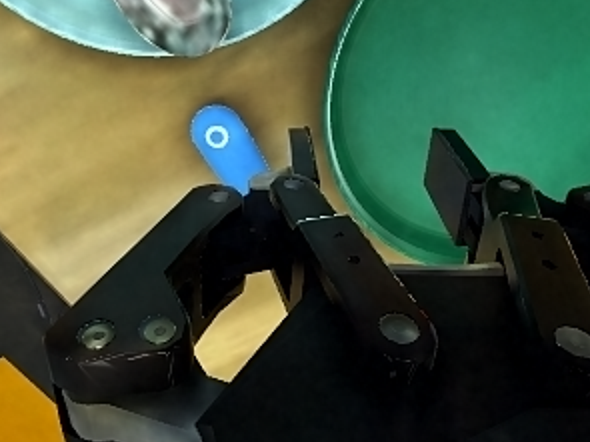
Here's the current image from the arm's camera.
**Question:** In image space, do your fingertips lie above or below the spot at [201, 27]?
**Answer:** below

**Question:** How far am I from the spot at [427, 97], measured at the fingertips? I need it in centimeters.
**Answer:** 8.9

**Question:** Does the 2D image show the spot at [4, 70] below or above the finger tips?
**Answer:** above

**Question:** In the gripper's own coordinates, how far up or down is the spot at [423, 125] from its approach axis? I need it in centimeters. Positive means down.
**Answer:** 2.0

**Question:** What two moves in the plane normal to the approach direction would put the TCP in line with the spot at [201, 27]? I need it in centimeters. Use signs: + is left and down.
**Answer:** 6.1, -3.0

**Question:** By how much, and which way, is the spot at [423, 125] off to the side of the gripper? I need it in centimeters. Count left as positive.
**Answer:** -4.3

